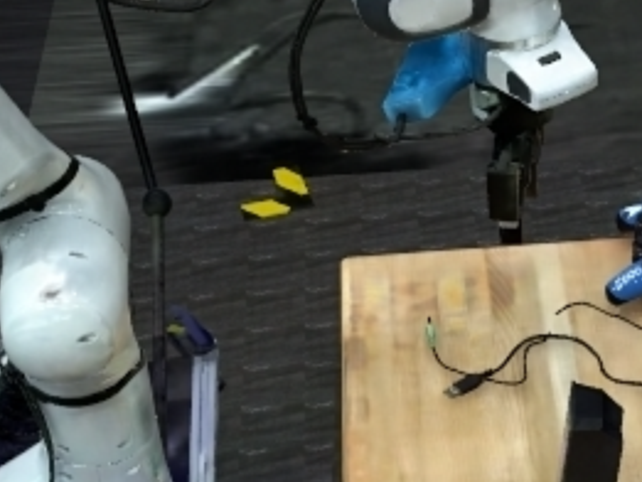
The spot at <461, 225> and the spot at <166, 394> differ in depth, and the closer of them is the spot at <166, 394>.
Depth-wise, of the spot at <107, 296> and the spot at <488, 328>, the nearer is the spot at <107, 296>.
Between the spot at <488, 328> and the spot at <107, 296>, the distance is 0.5 m.
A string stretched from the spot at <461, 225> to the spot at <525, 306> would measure 1.8 m.
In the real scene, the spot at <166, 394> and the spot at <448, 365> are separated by 0.3 m, point to point.
